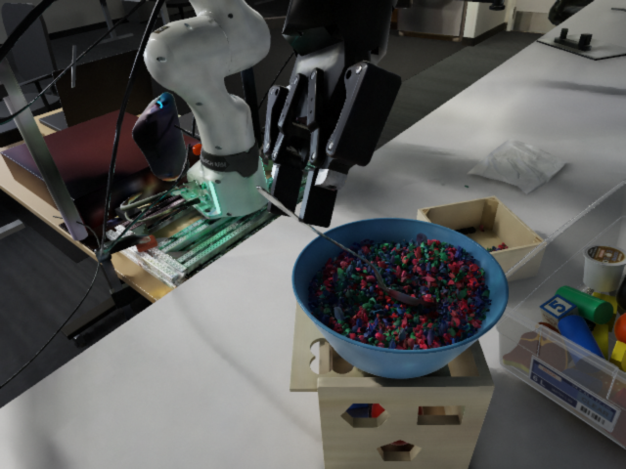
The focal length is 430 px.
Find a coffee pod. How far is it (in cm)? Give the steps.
Location: (605, 259)
Endpoints: (604, 244), (604, 292)
Span in pixels = 292 - 244 = 48 px
True span ≈ 6.2 cm
Distance = focal length × true span / span in pixels = 430 × 6.2 / 48 = 55.5 cm
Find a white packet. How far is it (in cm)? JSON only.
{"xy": [509, 165], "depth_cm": 88.4}
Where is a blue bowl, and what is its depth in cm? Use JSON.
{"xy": [406, 361], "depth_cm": 30.4}
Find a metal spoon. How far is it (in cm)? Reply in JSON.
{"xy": [412, 300], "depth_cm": 36.6}
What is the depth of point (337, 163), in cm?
27.7
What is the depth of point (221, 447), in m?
0.458
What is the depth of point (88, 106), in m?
1.401
